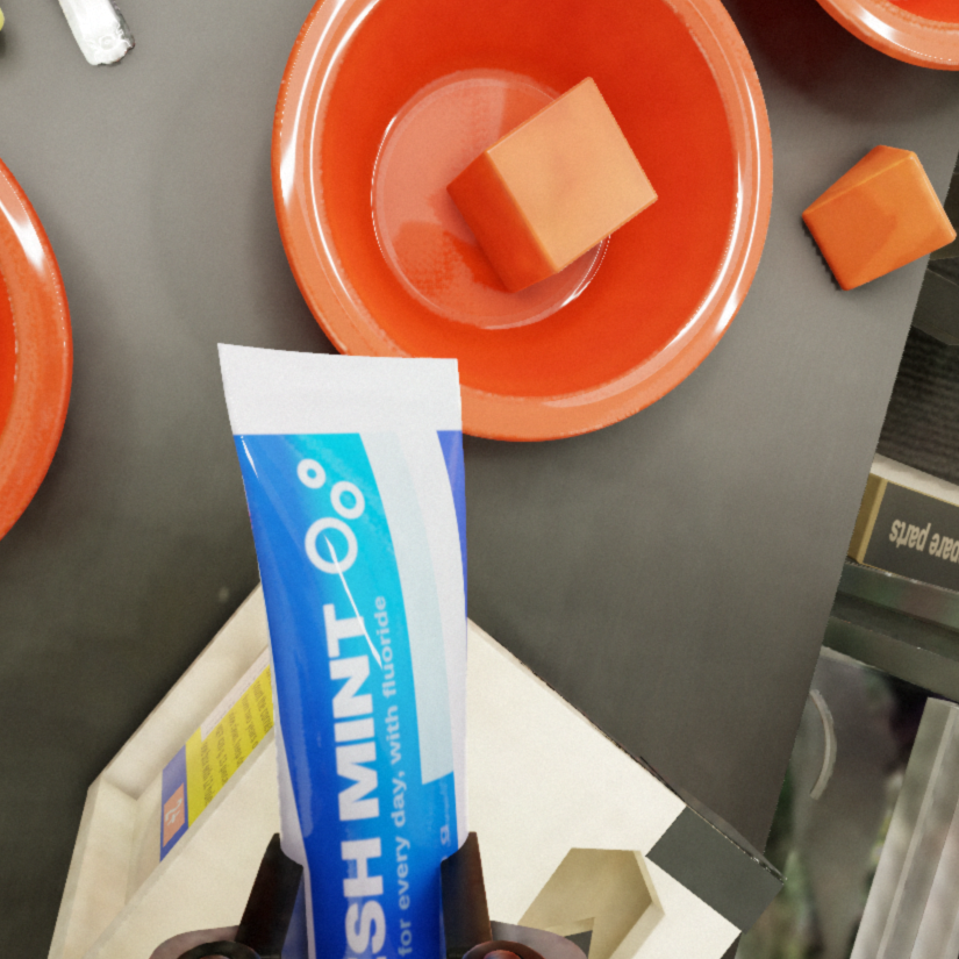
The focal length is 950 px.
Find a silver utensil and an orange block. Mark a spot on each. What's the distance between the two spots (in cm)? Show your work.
Silver utensil: pixel (100, 44), depth ≈ 32.2 cm
Orange block: pixel (529, 223), depth ≈ 32.0 cm
Offset in the image plane ≈ 15.7 cm
Depth offset = 32.2 - 32.0 = 0.2 cm
Total distance = √(offset in the image plane² + depth offset²) = √(15.7² + 0.2²) = 15.7 cm
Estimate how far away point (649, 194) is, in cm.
32.9
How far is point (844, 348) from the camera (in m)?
0.412
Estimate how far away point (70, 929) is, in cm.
25.5
